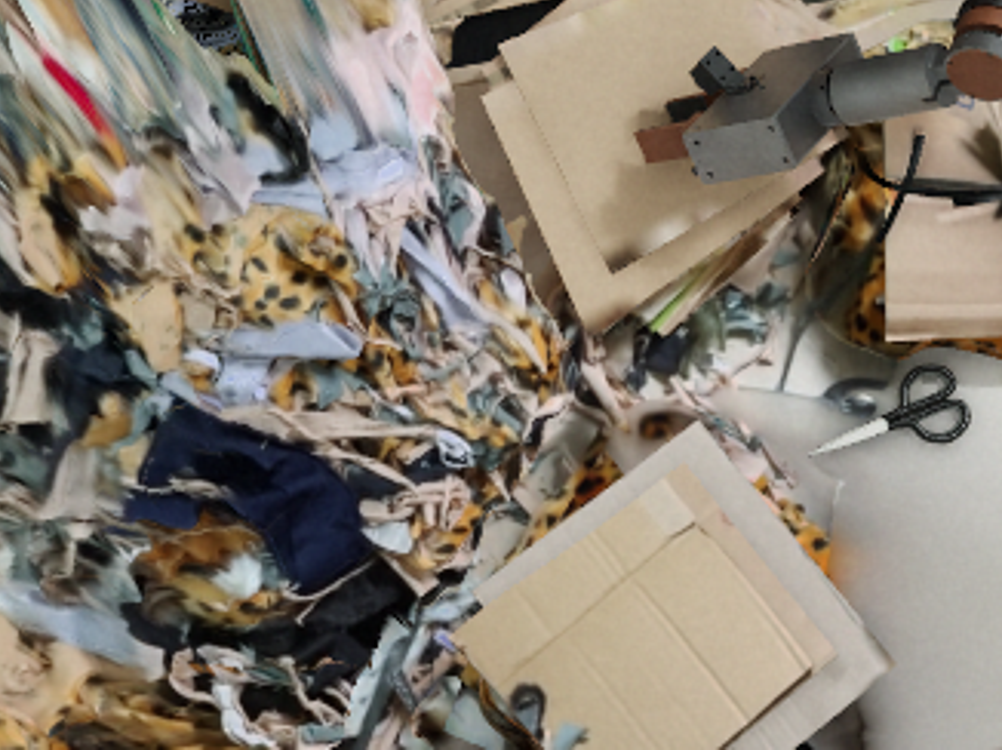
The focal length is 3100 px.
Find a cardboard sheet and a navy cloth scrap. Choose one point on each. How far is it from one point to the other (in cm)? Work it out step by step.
Cardboard sheet: pixel (677, 656), depth ≈ 230.0 cm
Navy cloth scrap: pixel (324, 505), depth ≈ 226.6 cm
Offset in the image plane ≈ 28.5 cm
Depth offset = 230.0 - 226.6 = 3.4 cm
Total distance = sqrt(offset in the image plane^2 + depth offset^2) = sqrt(28.5^2 + 3.4^2) = 28.7 cm
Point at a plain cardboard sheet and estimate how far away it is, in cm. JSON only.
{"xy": [785, 723], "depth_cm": 229.2}
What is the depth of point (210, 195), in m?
2.28
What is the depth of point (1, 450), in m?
2.33
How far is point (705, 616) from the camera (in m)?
2.31
